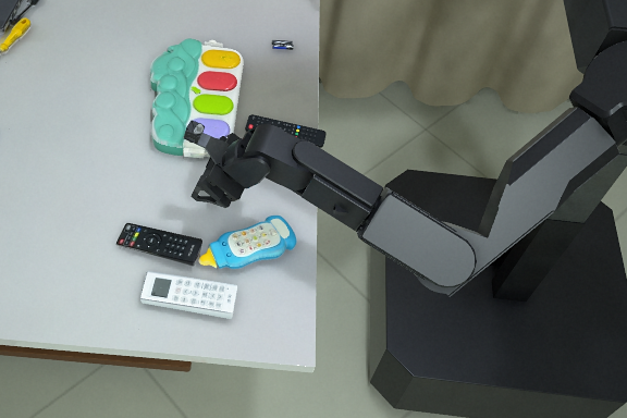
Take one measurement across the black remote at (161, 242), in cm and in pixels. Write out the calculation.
Actual size: about 14.8 cm
Edges: (121, 231), (200, 253)
Size in the image = sqrt((200 - 121)^2 + (253 - 231)^2) = 82 px
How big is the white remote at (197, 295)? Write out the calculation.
Actual size: about 15.4 cm
Edges: (142, 285), (234, 302)
Size in the image = sqrt((234 - 142)^2 + (302 - 285)^2) = 94 px
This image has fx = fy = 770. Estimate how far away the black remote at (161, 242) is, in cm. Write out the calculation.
Distance = focal length * actual size / size in the image = 770 * 14.8 / 82 = 139.0 cm
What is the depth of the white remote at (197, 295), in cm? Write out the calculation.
Distance = focal length * actual size / size in the image = 770 * 15.4 / 94 = 126.1 cm
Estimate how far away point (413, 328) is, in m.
1.853
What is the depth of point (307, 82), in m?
1.572
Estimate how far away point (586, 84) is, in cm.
112.6
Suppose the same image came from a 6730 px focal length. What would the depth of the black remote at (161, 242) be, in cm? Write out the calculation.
Distance = focal length * actual size / size in the image = 6730 * 14.8 / 82 = 1214.7 cm
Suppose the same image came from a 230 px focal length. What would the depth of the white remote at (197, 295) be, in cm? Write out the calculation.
Distance = focal length * actual size / size in the image = 230 * 15.4 / 94 = 37.7 cm
